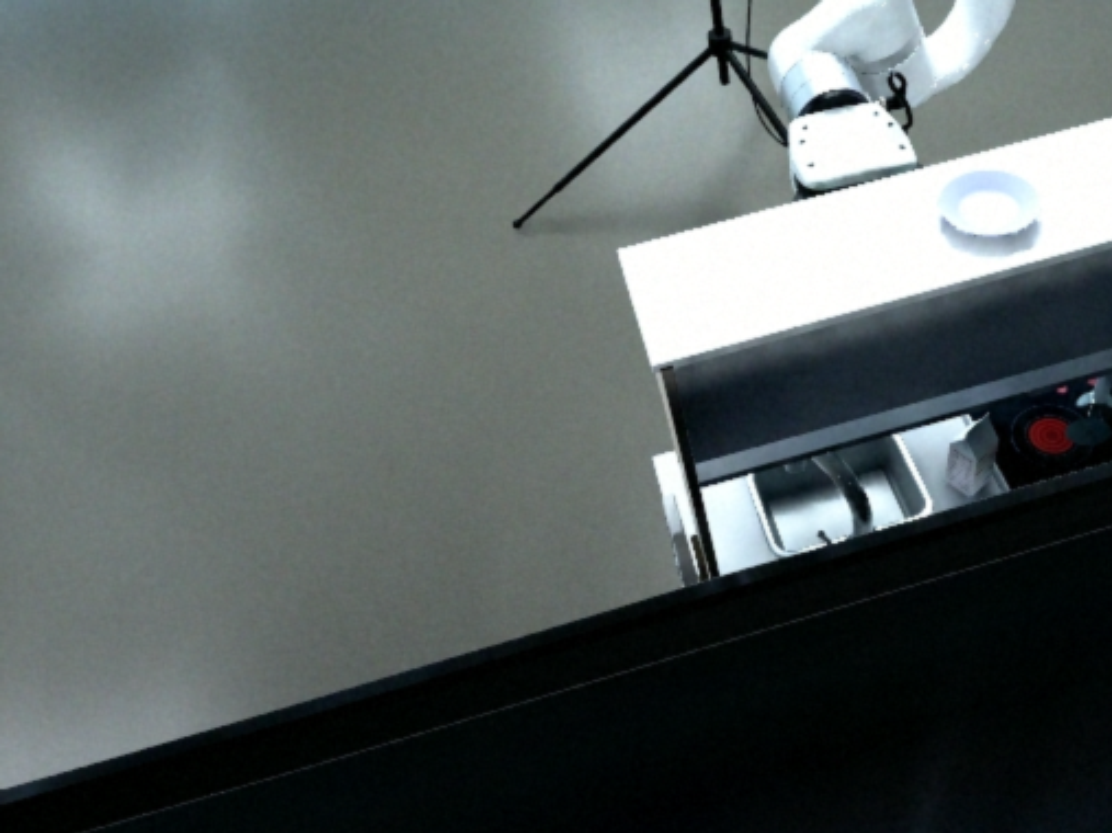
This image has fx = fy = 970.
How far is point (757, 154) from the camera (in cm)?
229.3
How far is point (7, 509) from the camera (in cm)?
191.8
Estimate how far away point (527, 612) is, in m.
1.632
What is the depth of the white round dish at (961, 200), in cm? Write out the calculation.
Physical size ≈ 7.2 cm
Edge pixels: (937, 202), (1041, 202)
Size in pixels = 1041 - 937 = 104 px
Distance = focal length × physical size / size in pixels = 970 × 7.2 / 104 = 67.2 cm
